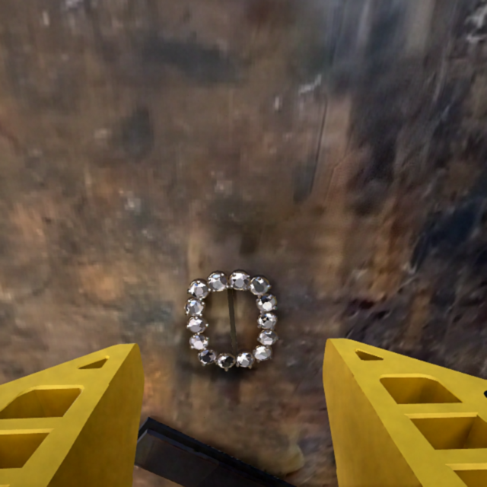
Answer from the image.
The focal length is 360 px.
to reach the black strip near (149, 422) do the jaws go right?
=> No
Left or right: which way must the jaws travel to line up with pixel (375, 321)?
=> right
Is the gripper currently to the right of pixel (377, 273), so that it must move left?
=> No
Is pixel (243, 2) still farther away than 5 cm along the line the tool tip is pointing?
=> No
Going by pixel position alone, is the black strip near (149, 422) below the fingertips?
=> Yes
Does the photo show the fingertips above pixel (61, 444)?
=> Yes
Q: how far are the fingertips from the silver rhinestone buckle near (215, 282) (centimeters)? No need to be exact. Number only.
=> 2
